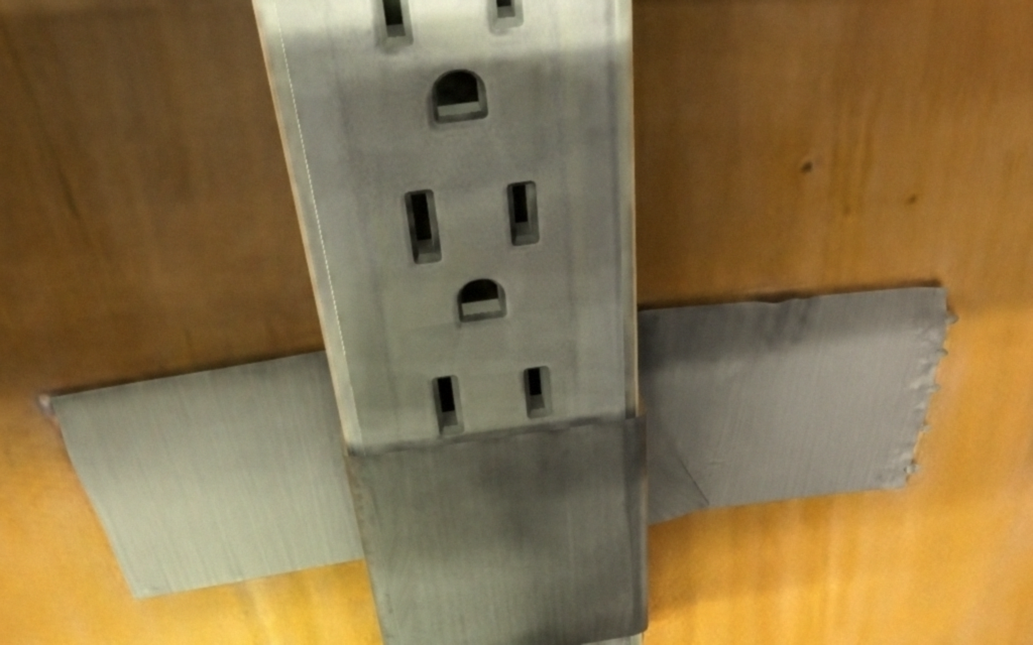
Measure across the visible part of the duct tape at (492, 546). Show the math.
Real size ≈ 14.9 cm
Opposite edges: (109, 539), (917, 439)
Size in the image = √((917 - 109)² + (539 - 439)²) = 814 px
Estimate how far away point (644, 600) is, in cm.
17.9
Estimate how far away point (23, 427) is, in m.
0.177
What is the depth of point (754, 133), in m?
0.169
